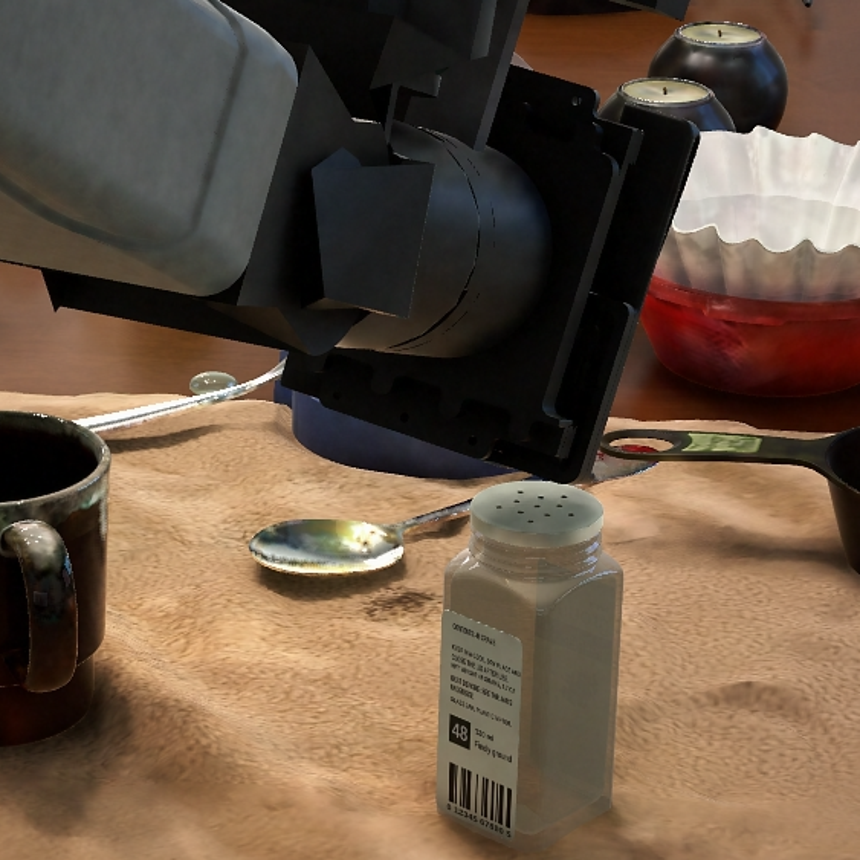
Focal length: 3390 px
A gripper closing on the shaker at (538, 622) needs an opening of about 5.3 cm.
Looking at the shaker at (538, 622) and the metal spoon at (336, 547), what sits nearer the lens is the shaker.
